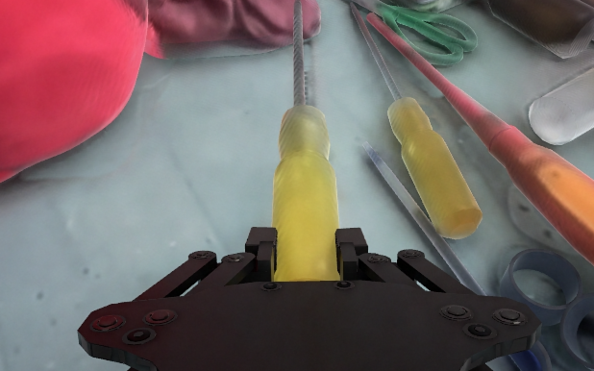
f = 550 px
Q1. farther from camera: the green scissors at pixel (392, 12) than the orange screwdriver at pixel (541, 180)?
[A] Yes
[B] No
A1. A

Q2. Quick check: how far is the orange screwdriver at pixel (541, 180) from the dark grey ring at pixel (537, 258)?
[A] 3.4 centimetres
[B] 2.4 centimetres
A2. A

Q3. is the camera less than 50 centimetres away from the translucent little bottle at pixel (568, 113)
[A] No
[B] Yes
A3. B

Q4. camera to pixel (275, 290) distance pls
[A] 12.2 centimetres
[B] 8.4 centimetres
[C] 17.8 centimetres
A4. A

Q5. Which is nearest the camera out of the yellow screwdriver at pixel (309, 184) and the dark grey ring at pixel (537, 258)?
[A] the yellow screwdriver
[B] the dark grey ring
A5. A

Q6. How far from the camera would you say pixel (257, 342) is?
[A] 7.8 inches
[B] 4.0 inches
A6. B

